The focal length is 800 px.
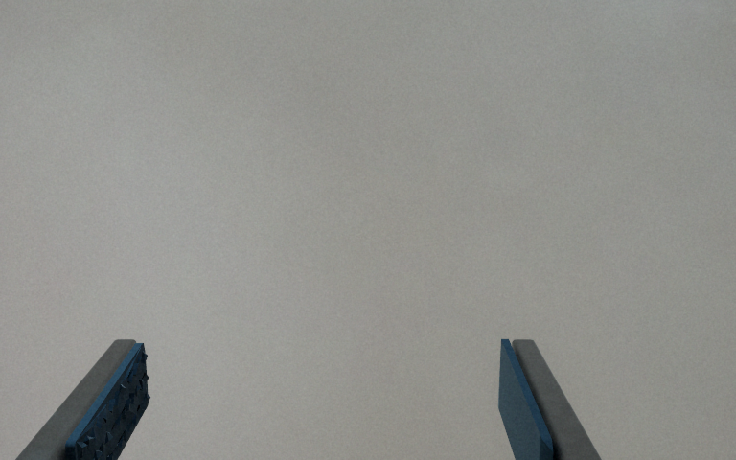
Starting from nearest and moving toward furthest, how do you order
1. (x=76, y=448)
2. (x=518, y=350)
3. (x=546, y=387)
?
(x=76, y=448) < (x=546, y=387) < (x=518, y=350)

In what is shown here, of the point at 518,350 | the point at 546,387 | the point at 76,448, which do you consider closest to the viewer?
the point at 76,448

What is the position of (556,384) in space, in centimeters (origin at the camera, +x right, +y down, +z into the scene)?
(4.4, 3.6, 18.8)

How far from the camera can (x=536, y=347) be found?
0.21 metres

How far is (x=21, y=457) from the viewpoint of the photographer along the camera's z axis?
15.7 cm

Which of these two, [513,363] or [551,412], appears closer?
[551,412]

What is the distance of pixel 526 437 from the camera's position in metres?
0.18

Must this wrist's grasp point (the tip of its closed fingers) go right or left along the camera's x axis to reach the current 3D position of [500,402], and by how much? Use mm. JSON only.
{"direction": "right", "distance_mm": 47}

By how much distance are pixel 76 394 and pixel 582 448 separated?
11.2 centimetres

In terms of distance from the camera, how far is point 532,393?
7.37 inches

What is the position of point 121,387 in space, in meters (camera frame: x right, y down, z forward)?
(-0.059, 0.038, 0.192)

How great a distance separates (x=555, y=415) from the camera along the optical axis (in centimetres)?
17.3

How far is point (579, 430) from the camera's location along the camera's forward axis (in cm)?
16.7

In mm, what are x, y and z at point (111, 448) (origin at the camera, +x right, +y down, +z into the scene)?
(-60, 51, 186)

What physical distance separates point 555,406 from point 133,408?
4.12 inches

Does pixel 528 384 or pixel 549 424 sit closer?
pixel 549 424

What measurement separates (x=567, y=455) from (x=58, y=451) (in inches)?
3.99

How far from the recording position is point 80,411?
0.574ft

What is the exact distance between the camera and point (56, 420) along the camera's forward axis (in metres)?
0.17

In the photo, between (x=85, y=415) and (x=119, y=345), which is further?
(x=119, y=345)

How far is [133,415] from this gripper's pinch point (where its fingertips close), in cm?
5.0

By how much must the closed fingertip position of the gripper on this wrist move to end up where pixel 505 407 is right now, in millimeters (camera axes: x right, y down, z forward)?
(47, 7, -10)

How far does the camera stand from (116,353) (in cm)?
20.5

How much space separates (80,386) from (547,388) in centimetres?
10.9
